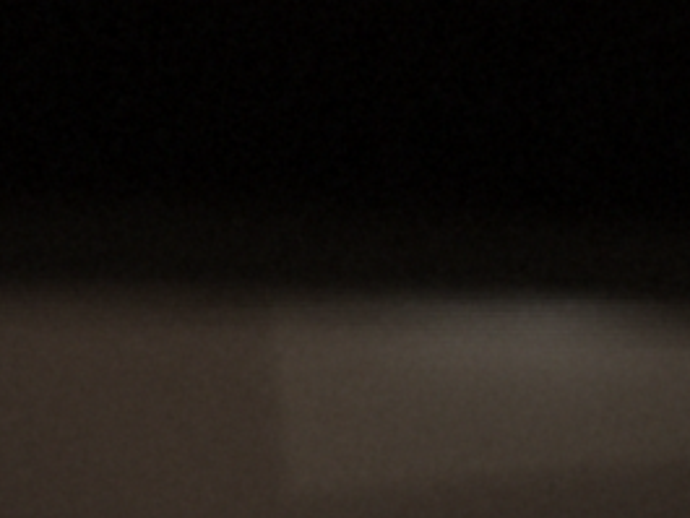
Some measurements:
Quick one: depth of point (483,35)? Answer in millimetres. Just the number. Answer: 64
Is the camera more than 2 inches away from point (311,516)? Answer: Yes.
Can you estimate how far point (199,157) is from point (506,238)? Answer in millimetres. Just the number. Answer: 15
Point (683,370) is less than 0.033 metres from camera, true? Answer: No.
